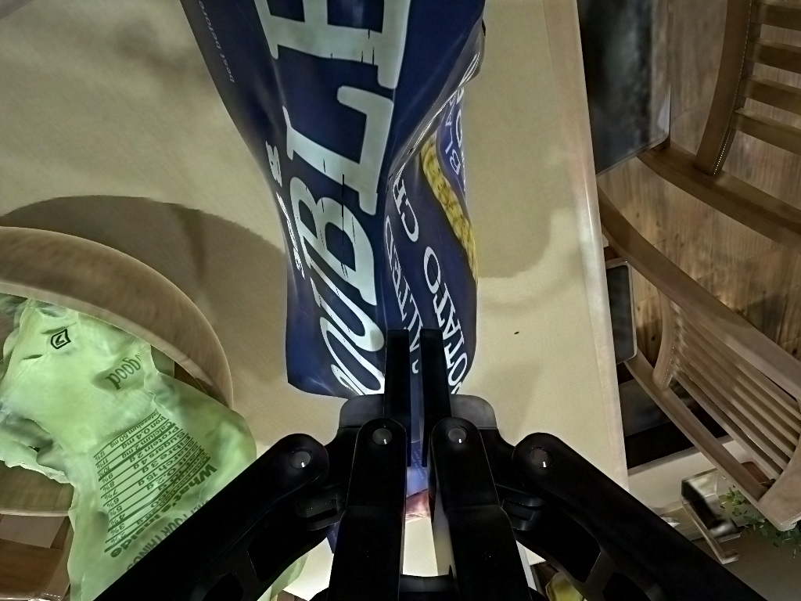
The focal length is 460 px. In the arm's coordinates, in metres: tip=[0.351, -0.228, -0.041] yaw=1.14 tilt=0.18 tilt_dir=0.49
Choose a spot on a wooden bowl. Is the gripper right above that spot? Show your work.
Wooden bowl: at (117, 281)
Spot straight below the gripper: (405, 315)
Error right in the image ≈ -0.163 m
Error up in the image ≈ -0.068 m, after correcting for the viewing angle (in raw pixels, the point is above the landing spot)
Image right, in the arm's axes = (cos(yaw), sin(yaw)) = (cos(1.14), sin(1.14)) = (0.418, 0.909)
Image up, in the arm's axes = (-sin(yaw), cos(yaw)) = (-0.909, 0.418)
Move = error right × image right + error up × image up = -0.163 × (0.418, 0.909) + (-0.068) × (-0.909, 0.418) = (-0.006, -0.177) m
New position = tip + move = (0.351, -0.228) + (-0.006, -0.177) = (0.345, -0.405) m
Length of the move = √((-0.006)² + (-0.177)²) = 0.177 m
Lined up (within 0.02 m)? 0.177 ≥ 0.02, so no
